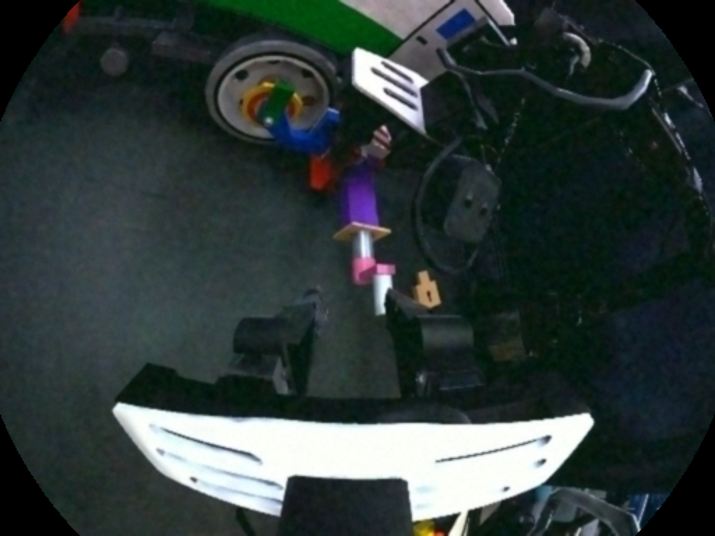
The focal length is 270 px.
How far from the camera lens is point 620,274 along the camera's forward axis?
405 millimetres

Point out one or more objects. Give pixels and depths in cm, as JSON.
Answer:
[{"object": "housing", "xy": [360, 196], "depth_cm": 23.4}]

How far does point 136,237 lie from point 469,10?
1.133 feet

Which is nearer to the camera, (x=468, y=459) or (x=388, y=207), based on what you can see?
(x=468, y=459)

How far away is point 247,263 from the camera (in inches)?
9.71

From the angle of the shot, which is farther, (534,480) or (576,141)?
(576,141)

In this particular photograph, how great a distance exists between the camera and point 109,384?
137 millimetres

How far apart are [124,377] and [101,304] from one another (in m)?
0.065

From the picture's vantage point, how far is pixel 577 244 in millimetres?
467

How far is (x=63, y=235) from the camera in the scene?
0.434ft

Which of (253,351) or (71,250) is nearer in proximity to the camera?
(253,351)

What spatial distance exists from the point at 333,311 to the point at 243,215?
142mm

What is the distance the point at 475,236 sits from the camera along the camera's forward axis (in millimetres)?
159

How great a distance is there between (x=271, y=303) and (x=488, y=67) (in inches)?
10.32

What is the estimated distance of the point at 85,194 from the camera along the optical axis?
0.495ft

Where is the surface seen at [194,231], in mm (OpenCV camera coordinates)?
(-155, -35, 220)

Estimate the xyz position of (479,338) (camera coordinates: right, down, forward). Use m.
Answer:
(0.211, 0.122, 0.416)

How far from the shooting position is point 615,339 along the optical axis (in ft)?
1.234
